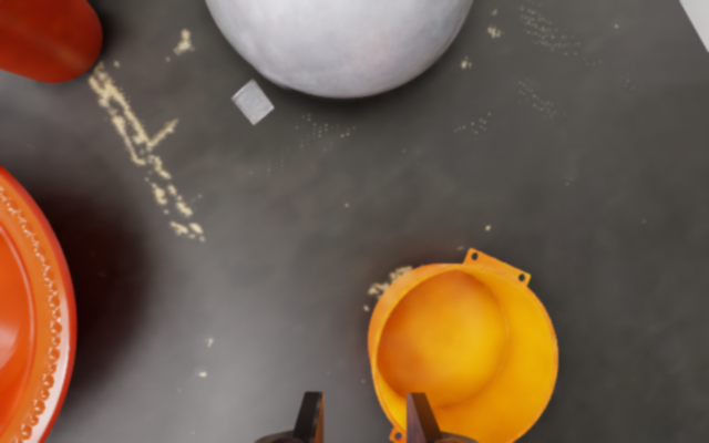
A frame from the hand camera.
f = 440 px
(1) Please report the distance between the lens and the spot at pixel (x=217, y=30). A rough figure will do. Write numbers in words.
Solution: Twenty-three centimetres.
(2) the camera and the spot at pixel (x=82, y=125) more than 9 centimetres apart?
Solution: Yep.
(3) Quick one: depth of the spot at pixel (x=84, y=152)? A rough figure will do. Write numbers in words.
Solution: Twenty-two centimetres.
